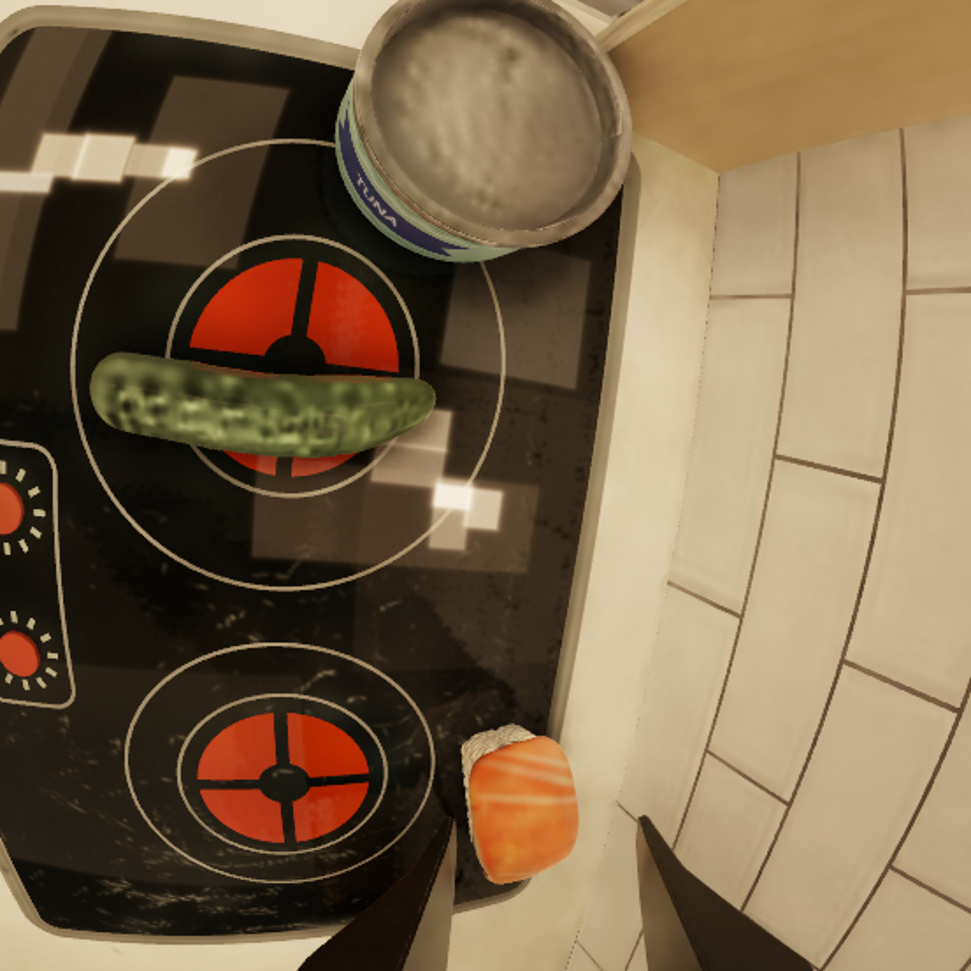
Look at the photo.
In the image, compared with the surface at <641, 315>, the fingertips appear lower.
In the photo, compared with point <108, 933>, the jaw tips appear higher.
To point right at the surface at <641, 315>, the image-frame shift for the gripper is up.
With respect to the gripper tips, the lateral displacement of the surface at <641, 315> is 3.0 centimetres to the right.
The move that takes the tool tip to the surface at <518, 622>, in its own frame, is 0.8 centimetres to the left, 6.4 centimetres up and 1.5 centimetres forward.
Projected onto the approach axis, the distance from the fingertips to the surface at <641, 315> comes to 2.2 centimetres.
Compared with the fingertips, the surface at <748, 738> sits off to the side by 6.2 centimetres to the right.
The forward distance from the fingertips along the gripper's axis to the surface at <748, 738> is 0.9 centimetres.
